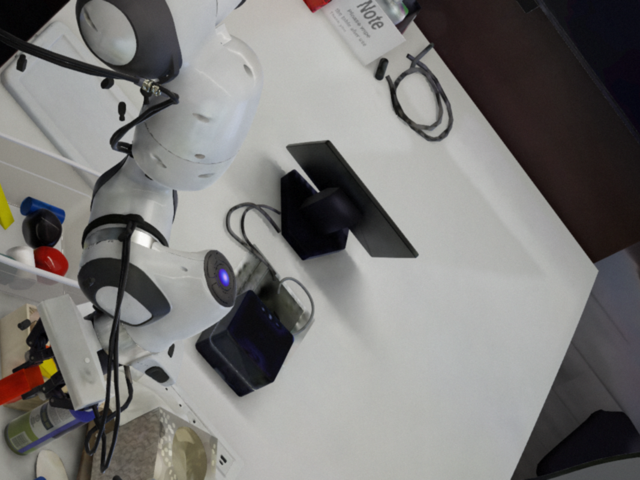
Prompt: Is the black ball @ (x=44, y=233) more in the foreground than the spot at (x=600, y=210)?
Response: Yes

Prompt: Is the red block @ (x=16, y=389) more in the foreground than the black screen @ (x=327, y=225)?
Response: Yes

Prompt: Is the yellow wedge @ (x=2, y=210) more in the foreground than the spot at (x=144, y=366)?
Response: No

Prompt: Is the spot at (x=441, y=312) more in the foreground than the spot at (x=63, y=99)?
Response: No

Prompt: Is the spot at (x=592, y=152) more in the foreground than the spot at (x=269, y=371)?
Response: No

